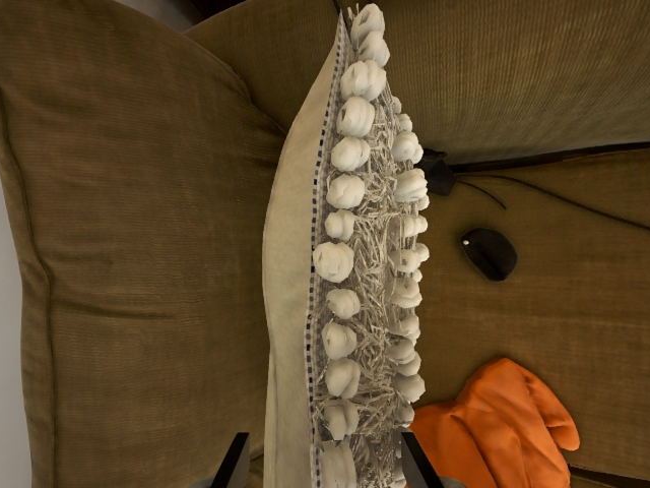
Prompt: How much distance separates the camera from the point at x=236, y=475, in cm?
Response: Roughly 11.1 centimetres.

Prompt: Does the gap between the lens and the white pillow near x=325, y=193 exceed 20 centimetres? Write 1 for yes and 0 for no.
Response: 0

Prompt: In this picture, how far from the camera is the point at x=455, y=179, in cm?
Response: It's about 47.5 centimetres away.

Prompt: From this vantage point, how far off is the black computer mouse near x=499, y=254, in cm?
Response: About 42.1 centimetres from the camera.

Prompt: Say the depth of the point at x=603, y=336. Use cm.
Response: Around 40.4 centimetres.

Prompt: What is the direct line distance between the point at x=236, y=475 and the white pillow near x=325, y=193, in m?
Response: Best guess: 0.144 metres.

